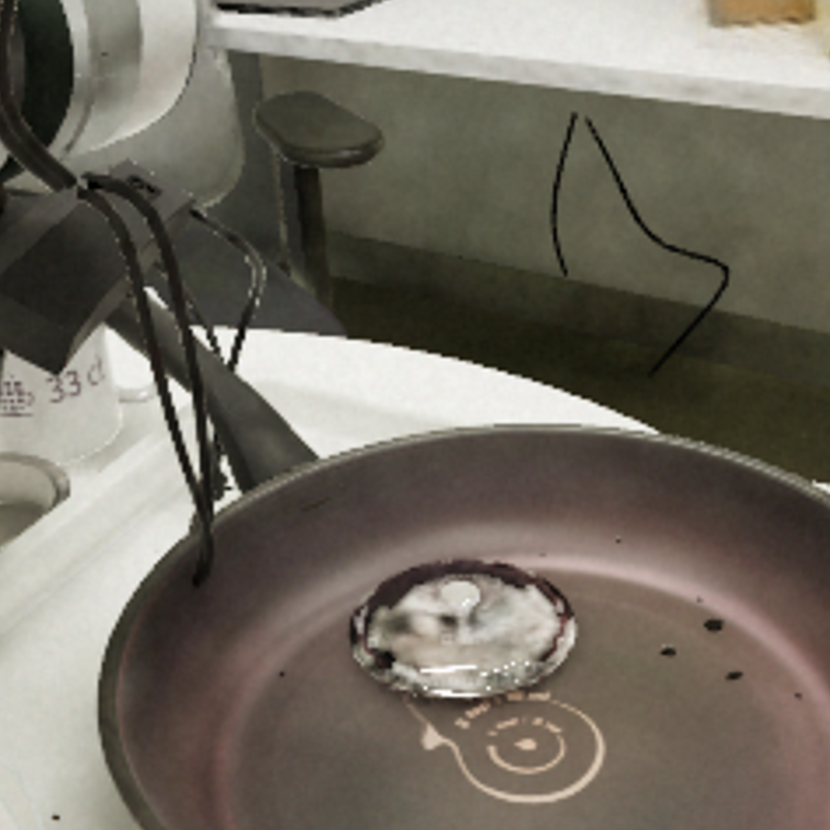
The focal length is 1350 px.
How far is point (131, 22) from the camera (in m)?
0.410
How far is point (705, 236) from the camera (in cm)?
224.6
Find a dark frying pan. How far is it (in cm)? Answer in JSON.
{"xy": [733, 681], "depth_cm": 53.9}
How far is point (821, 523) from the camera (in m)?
0.552
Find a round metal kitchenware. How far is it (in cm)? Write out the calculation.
Position in the image: (453, 642)
Edges: (350, 630), (573, 630)
Size in the image = 573 − 350 = 223 px
Physical size ≈ 9.5 cm
Depth = focal length × physical size / size in the image = 1350 × 9.5 / 223 = 57.5 cm
